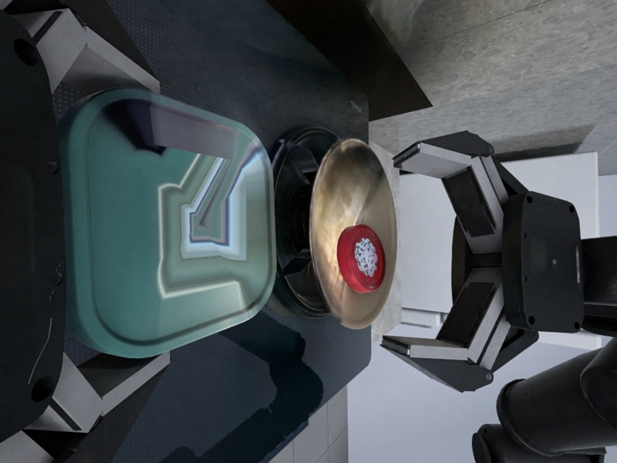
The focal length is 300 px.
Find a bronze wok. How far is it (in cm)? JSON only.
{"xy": [360, 172], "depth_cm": 37.2}
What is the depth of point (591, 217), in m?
0.906
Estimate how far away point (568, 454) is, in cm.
38.1
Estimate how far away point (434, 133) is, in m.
0.839
